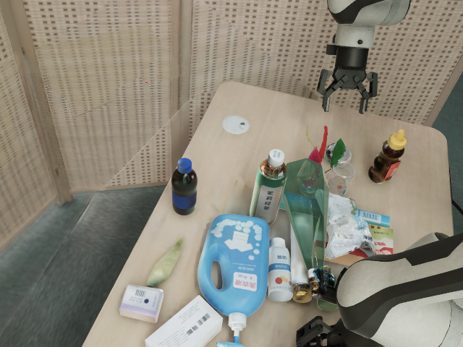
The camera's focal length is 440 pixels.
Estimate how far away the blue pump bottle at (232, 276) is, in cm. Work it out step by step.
Real size ≈ 21.1 cm
Opposite edges: (229, 314), (237, 214)
Apparent size = √((237 − 229)² + (314 − 214)²) = 100 px
Depth = focal length × real size / apparent size = 440 × 21.1 / 100 = 92.8 cm
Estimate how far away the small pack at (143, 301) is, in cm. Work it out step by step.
Real size ≈ 7.4 cm
Opposite edges: (122, 297), (160, 306)
Apparent size = √((160 − 122)² + (306 − 297)²) = 39 px
Depth = focal length × real size / apparent size = 440 × 7.4 / 39 = 83.5 cm
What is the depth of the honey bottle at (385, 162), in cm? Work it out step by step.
Real size ≈ 6.1 cm
Opposite edges: (375, 157), (397, 169)
Apparent size = √((397 − 375)² + (169 − 157)²) = 25 px
Depth = focal length × real size / apparent size = 440 × 6.1 / 25 = 107.4 cm
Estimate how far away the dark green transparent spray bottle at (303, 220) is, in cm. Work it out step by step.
Real size ≈ 20.5 cm
Opposite edges: (301, 255), (308, 159)
Apparent size = √((308 − 301)² + (255 − 159)²) = 96 px
Depth = focal length × real size / apparent size = 440 × 20.5 / 96 = 94.0 cm
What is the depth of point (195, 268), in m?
0.924
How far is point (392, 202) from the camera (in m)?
1.091
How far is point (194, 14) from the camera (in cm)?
134.2
